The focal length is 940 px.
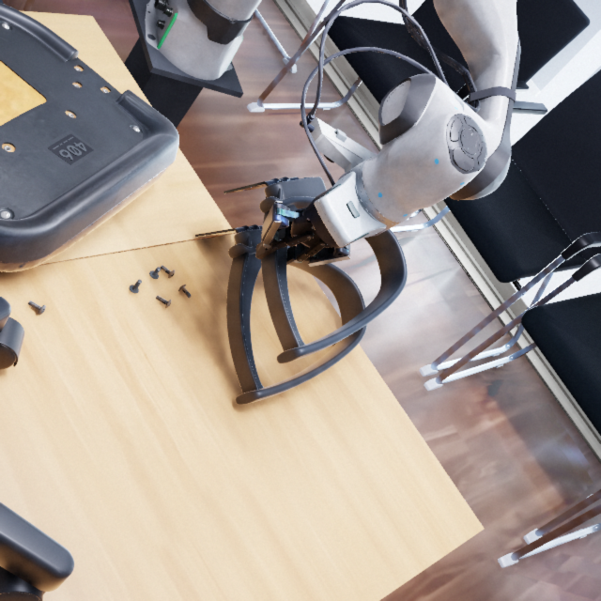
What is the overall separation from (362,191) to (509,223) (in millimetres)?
1746

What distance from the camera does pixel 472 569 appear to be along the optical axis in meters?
2.492

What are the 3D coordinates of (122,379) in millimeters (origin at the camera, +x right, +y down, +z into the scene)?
(-231, 103, 1227)

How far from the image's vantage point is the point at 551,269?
2620mm

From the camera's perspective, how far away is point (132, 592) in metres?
1.054

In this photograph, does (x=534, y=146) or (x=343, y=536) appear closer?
(x=343, y=536)

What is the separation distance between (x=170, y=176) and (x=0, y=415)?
57.2 centimetres

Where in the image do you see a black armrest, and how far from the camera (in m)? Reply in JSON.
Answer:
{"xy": [393, 280], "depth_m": 1.440}

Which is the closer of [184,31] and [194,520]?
[194,520]

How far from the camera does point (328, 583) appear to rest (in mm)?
1215

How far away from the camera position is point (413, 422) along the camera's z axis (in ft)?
8.927

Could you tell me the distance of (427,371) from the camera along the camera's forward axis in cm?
287.5

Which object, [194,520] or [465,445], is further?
[465,445]

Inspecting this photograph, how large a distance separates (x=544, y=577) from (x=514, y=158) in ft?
4.263

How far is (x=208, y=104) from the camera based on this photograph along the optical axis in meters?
3.114

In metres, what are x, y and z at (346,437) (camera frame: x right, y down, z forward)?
(0.069, 0.203, 1.399)

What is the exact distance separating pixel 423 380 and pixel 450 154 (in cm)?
186.8

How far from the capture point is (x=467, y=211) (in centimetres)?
269.9
